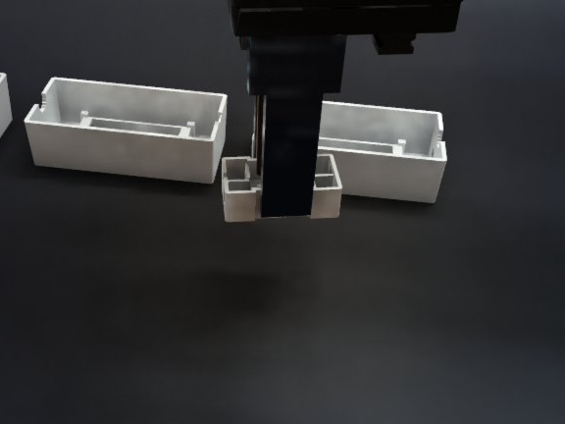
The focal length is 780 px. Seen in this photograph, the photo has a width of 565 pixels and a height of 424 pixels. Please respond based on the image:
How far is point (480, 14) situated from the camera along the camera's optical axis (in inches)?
18.43

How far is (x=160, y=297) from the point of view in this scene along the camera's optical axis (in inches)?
10.88

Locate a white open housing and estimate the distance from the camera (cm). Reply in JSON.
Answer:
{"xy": [84, 120], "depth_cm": 34.3}

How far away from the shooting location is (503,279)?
0.29 m

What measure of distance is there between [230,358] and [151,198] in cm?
8.9

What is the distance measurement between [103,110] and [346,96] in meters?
0.12

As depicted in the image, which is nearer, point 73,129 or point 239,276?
point 239,276

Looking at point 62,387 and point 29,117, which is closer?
point 62,387

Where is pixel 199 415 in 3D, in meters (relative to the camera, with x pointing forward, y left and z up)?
(0.240, 0.025, -0.062)

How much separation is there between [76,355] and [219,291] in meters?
0.06

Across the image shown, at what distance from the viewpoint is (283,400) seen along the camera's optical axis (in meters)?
0.25

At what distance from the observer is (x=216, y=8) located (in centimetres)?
45.5

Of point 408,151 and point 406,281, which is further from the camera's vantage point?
point 408,151

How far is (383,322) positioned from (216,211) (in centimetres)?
8.3

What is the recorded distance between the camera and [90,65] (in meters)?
0.40

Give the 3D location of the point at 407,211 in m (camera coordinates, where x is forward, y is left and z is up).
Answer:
(0.321, -0.051, 0.000)

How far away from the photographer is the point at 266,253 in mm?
297

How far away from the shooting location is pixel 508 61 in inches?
16.73
